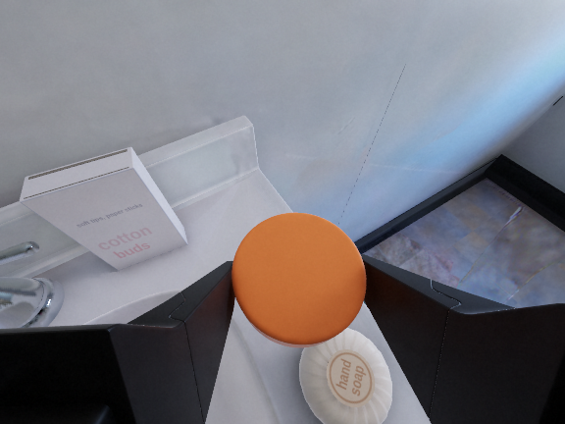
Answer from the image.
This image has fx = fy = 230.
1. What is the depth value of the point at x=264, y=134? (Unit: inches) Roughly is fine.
12 inches
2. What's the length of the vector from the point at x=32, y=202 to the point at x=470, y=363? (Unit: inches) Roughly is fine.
9 inches
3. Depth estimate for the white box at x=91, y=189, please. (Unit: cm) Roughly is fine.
15 centimetres
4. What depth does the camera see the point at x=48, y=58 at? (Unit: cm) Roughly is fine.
14 centimetres
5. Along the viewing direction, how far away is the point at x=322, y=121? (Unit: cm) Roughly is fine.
33 centimetres
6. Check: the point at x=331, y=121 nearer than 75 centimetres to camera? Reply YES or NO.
YES
